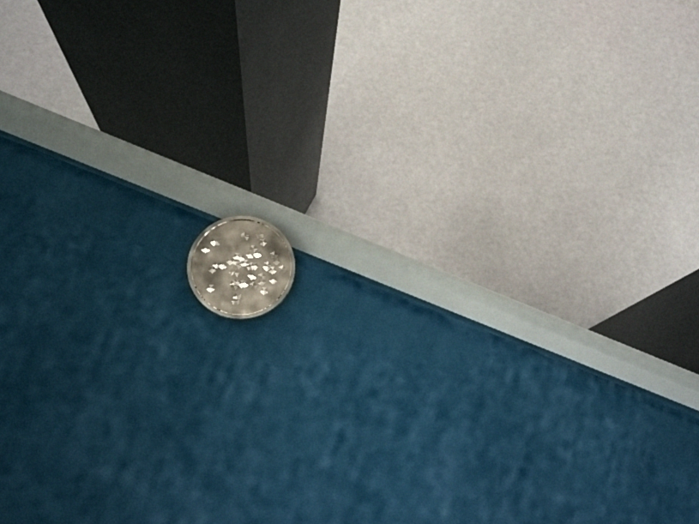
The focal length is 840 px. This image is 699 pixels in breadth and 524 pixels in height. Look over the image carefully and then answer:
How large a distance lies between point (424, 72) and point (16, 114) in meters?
0.89

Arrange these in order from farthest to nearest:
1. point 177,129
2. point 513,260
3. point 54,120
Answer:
point 513,260 → point 177,129 → point 54,120

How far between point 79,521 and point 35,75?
936mm

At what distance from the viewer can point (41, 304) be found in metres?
0.20

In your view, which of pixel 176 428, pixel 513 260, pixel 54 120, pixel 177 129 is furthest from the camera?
pixel 513 260

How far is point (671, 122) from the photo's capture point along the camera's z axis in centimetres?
107.7

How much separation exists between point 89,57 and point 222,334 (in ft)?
1.33

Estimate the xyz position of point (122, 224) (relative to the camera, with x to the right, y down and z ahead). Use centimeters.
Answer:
(-5.5, -0.9, 20.6)

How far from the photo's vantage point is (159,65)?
0.51 meters

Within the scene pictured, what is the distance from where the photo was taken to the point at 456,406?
0.20 metres

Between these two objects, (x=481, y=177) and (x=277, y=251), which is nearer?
(x=277, y=251)

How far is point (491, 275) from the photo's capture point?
39.35 inches

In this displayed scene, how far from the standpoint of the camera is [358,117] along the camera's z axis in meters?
1.04

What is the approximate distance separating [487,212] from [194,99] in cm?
56.0

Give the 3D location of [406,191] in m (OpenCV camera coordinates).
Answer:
(0.069, -0.086, 1.020)

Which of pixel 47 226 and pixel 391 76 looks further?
pixel 391 76

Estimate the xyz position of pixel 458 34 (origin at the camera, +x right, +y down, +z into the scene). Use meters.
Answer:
(0.142, -0.297, 1.085)

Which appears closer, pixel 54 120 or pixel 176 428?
pixel 176 428

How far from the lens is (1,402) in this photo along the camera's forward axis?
19.2 centimetres

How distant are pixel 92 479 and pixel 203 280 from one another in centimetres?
5.1

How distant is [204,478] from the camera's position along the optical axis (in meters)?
0.19

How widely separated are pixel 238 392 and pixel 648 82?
1022 millimetres

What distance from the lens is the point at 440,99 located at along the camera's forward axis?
1.06 m
